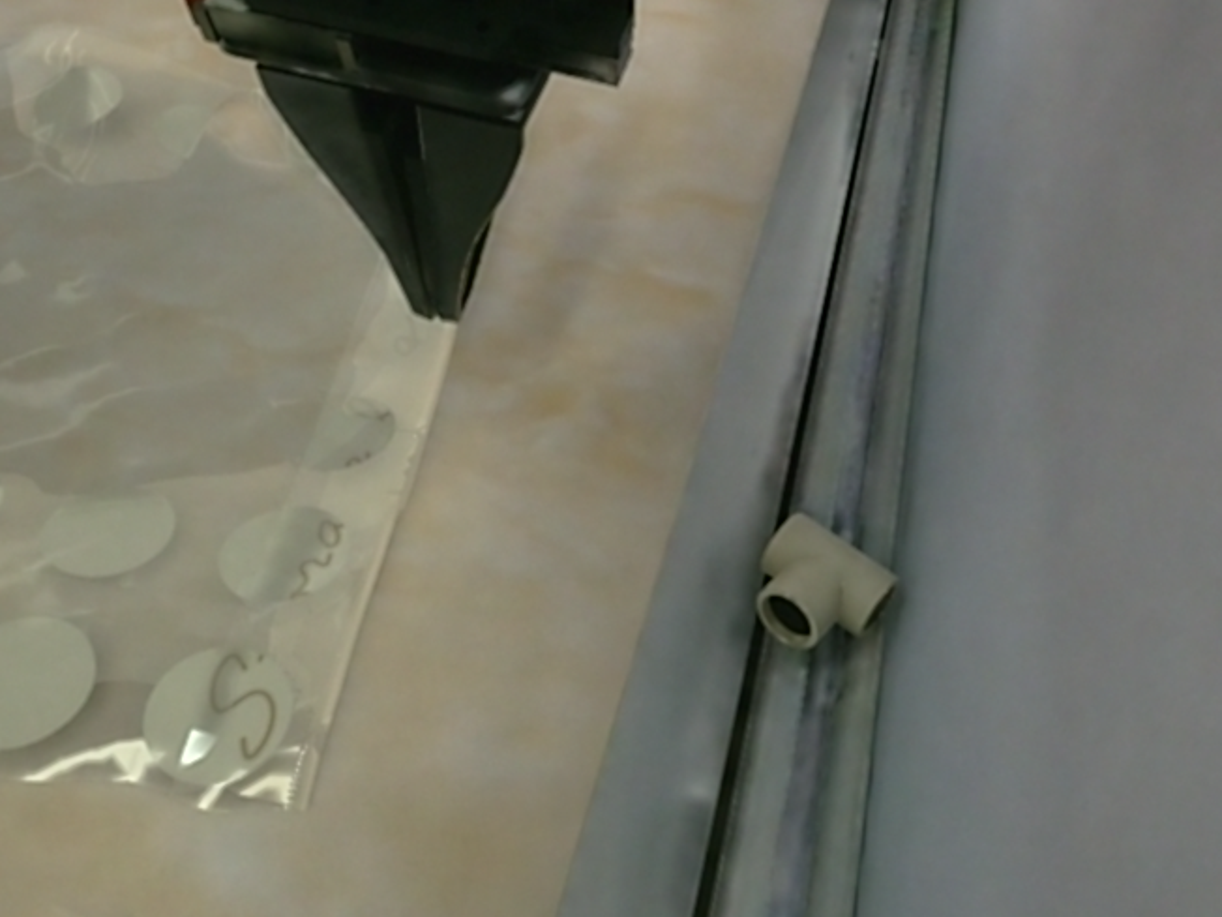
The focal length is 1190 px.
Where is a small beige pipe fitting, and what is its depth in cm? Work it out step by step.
Pixel: (806, 567)
Edge pixels: (763, 558), (869, 629)
Apparent size = sqrt((869 - 763)^2 + (629 - 558)^2) = 128 px
Actual size: about 3.5 cm
Distance from the camera = focal length * actual size / apparent size = 1190 * 3.5 / 128 = 32.5 cm
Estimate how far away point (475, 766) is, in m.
0.24
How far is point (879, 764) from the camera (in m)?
0.29
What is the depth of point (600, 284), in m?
0.36
